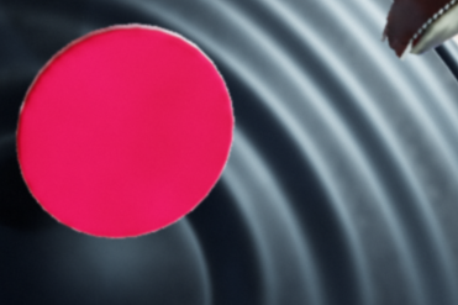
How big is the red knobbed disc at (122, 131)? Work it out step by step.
Actual span: about 4.2 cm
Edges: (45, 209), (203, 51)
Apparent span = sqrt((203 - 45)^2 + (209 - 51)^2) = 223 px
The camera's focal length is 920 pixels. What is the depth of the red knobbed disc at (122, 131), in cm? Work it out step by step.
Distance = focal length * actual span / apparent span = 920 * 4.2 / 223 = 17.3 cm
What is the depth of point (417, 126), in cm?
26.3
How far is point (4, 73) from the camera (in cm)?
20.9
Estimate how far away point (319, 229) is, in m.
0.23
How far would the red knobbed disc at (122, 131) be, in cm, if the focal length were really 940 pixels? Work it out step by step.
Distance = focal length * actual span / apparent span = 940 * 4.2 / 223 = 17.7 cm
